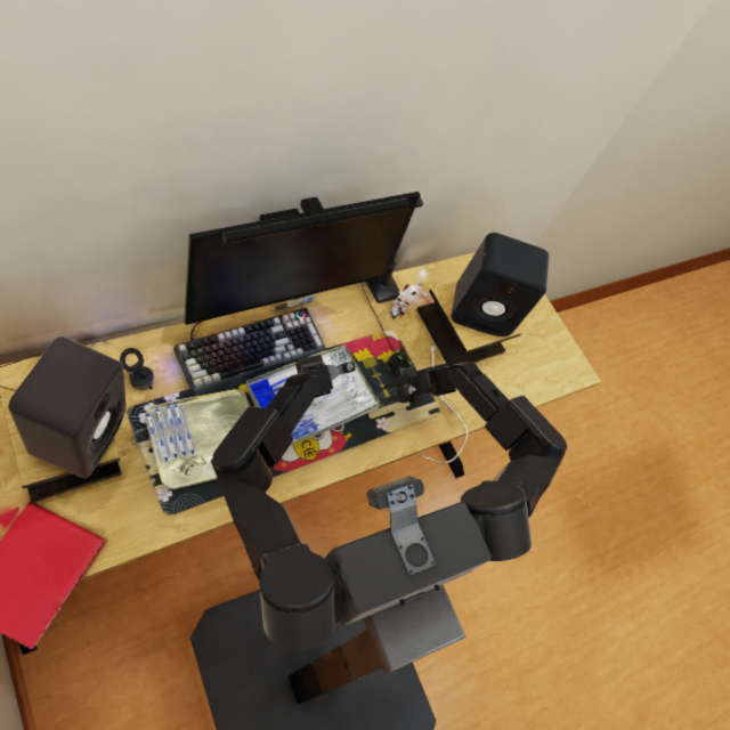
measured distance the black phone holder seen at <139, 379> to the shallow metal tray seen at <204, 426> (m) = 0.20
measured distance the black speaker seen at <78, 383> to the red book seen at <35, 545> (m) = 0.43
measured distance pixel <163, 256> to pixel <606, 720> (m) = 2.18
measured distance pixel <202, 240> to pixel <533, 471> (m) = 0.84
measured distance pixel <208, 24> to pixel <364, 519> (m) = 1.84
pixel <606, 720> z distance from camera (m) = 2.42
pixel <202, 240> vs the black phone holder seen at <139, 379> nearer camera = pixel <202, 240>
